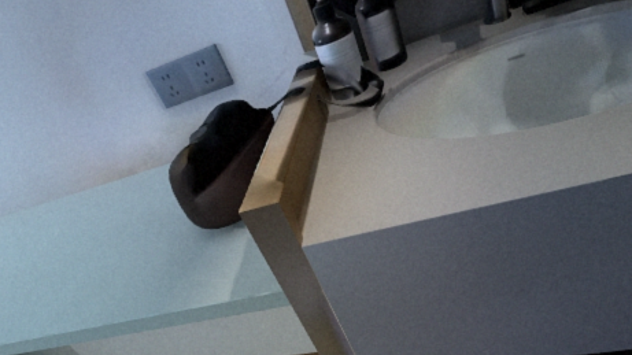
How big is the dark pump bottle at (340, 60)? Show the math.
Physical size ≈ 11.4 cm
Endpoints: (328, 22), (353, 97)
Apparent size = √((353 − 328)² + (97 − 22)²) = 79 px
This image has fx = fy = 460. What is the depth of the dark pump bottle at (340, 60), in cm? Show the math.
Distance from the camera = focal length × physical size / apparent size = 460 × 11.4 / 79 = 66.4 cm
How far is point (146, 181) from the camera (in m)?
1.07
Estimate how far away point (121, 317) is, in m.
0.67
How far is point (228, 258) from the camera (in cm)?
68.1
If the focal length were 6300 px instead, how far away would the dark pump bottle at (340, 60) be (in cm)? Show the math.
Distance from the camera = focal length × physical size / apparent size = 6300 × 11.4 / 79 = 909.1 cm
